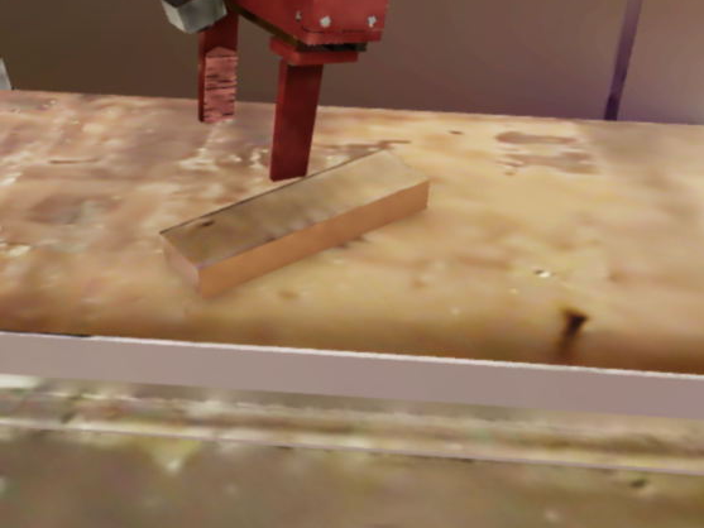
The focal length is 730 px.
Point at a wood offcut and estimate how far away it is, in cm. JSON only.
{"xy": [344, 187], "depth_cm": 50.5}
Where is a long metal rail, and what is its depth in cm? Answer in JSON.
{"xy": [415, 390], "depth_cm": 37.6}
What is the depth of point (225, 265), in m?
0.441
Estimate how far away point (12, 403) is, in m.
0.373
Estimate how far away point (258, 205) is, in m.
0.486
